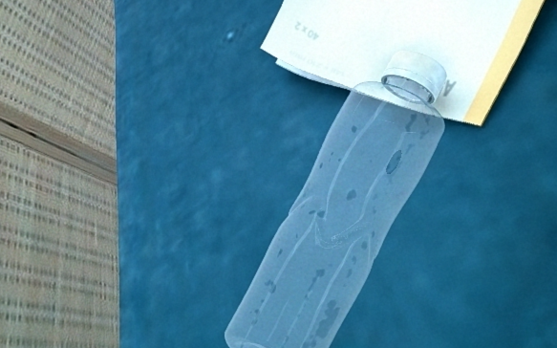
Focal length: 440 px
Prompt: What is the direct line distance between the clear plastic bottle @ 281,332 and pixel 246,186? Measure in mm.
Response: ~128 mm

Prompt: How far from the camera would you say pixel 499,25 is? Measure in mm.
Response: ~256 mm

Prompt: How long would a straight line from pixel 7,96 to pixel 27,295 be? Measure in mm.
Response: ~390 mm

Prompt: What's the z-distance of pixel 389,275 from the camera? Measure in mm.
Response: ~249 mm

